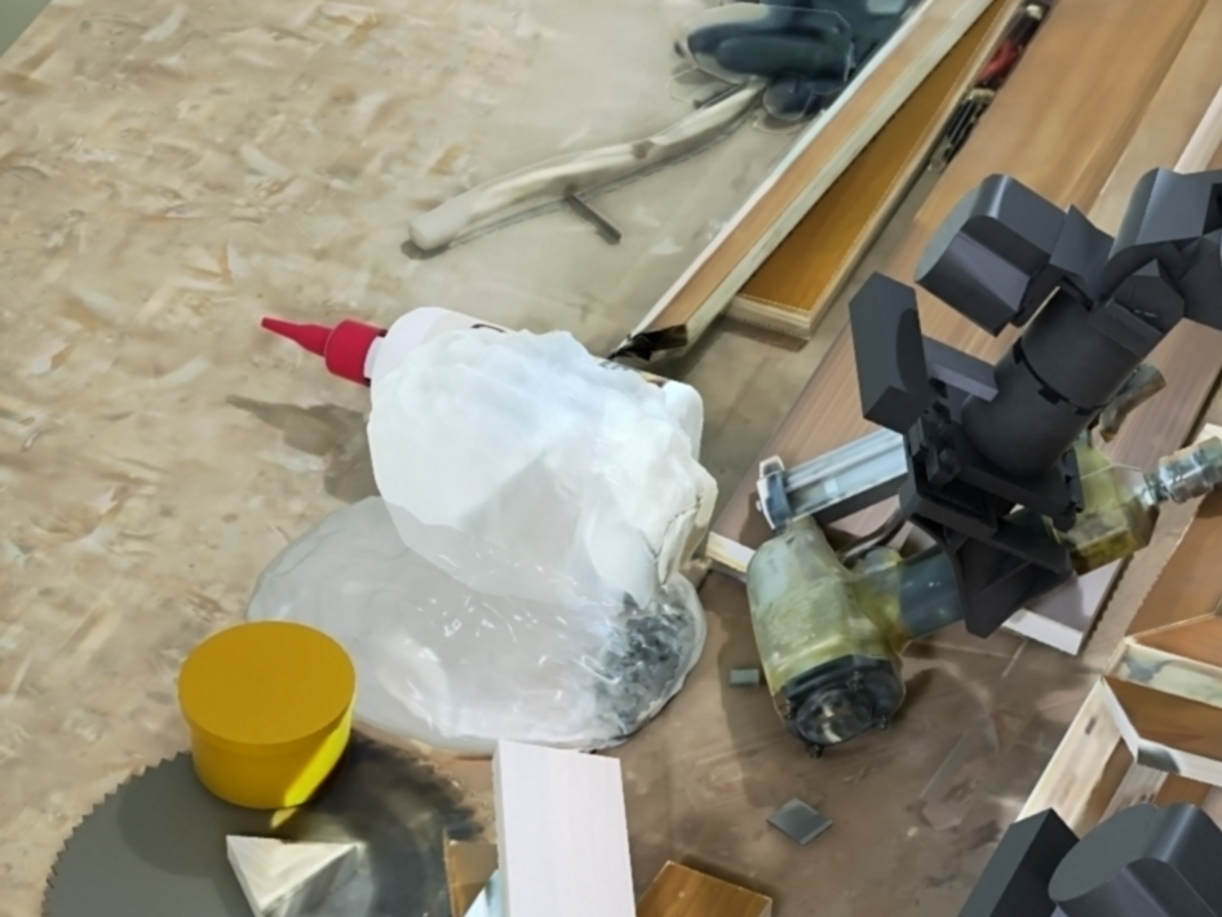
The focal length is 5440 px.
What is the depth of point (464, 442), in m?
2.863
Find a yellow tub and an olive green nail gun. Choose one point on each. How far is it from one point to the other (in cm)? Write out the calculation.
Yellow tub: pixel (301, 689), depth ≈ 281.9 cm
Olive green nail gun: pixel (809, 661), depth ≈ 284.7 cm
Difference in the image plane ≈ 26.3 cm
Depth difference = 284.7 - 281.9 = 2.8 cm
Distance = sqrt(difference in the image plane^2 + depth difference^2) = sqrt(26.3^2 + 2.8^2) = 26.4 cm
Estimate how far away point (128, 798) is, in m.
2.834
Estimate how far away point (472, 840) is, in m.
2.816
